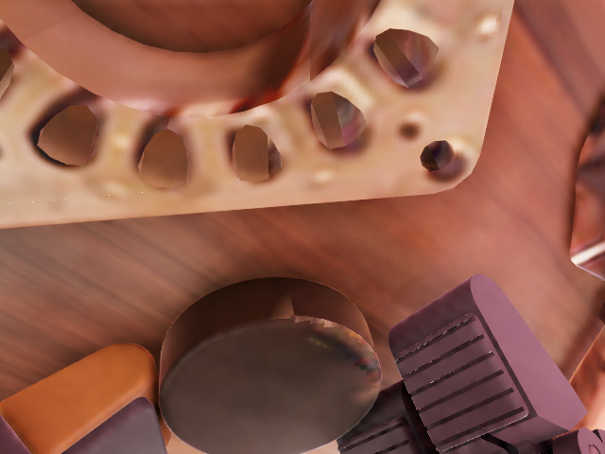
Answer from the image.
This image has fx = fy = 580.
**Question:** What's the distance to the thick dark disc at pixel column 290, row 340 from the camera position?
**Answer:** About 112 mm.

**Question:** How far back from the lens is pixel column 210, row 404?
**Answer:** I'd estimate 119 mm.

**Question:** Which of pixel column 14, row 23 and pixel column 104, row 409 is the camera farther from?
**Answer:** It's pixel column 104, row 409.

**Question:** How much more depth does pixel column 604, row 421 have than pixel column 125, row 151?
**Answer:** by 69 mm

